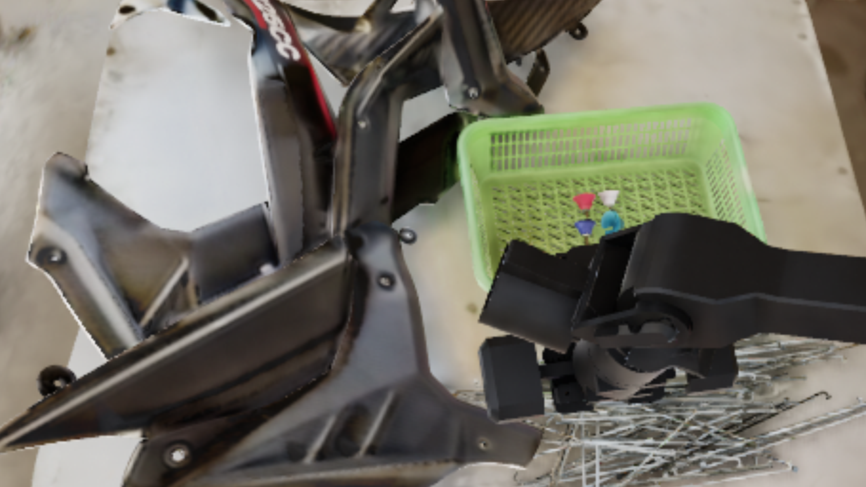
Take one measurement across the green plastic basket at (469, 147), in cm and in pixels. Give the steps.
Actual span ≈ 27.3 cm
Edges: (464, 209), (745, 159)
Span in the image = √((745 - 464)² + (209 - 159)²) = 285 px
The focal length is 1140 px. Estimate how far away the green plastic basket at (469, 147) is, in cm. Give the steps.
Depth = focal length · actual span / span in the image = 1140 · 27.3 / 285 = 109.2 cm
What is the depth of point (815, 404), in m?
1.037
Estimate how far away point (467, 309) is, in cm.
108.3
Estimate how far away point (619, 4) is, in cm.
128.9
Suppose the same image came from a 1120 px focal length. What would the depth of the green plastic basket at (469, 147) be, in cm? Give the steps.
Depth = focal length · actual span / span in the image = 1120 · 27.3 / 285 = 107.3 cm
